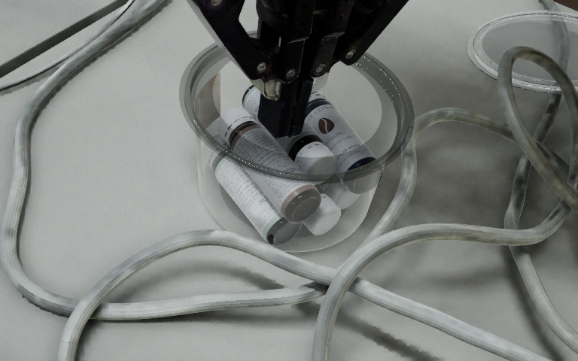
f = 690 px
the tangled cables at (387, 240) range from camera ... 33 cm
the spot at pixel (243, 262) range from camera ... 39 cm
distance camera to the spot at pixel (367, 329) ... 37 cm
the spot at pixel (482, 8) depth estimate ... 60 cm
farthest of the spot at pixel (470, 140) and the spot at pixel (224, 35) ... the spot at pixel (470, 140)
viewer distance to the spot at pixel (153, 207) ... 41 cm
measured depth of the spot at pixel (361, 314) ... 38 cm
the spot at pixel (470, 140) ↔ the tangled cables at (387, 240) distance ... 18 cm
